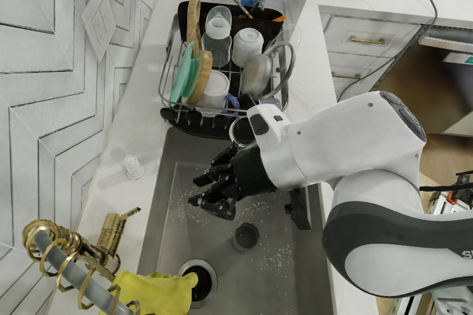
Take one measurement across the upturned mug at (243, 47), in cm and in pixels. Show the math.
Real size ≈ 8.0 cm
Edges: (232, 46), (261, 49)
Size in pixels = sqrt((261 - 232)^2 + (49 - 46)^2) = 29 px
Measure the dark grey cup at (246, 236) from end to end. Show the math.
Real size ≈ 8.2 cm
Edges: (246, 222), (246, 251)
Size in pixels = 251 - 222 = 29 px
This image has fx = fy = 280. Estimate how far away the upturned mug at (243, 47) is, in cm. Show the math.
Depth = focal length * real size / size in pixels = 280 * 8.0 / 29 = 77.2 cm
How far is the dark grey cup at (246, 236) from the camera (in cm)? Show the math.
Depth = focal length * real size / size in pixels = 280 * 8.2 / 29 = 79.2 cm
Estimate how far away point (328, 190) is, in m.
0.695
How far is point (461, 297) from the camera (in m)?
0.643
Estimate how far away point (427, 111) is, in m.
1.652
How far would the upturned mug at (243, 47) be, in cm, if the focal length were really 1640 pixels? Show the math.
Depth = focal length * real size / size in pixels = 1640 * 8.0 / 29 = 452.4 cm
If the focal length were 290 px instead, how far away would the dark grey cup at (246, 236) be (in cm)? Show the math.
Depth = focal length * real size / size in pixels = 290 * 8.2 / 29 = 82.0 cm
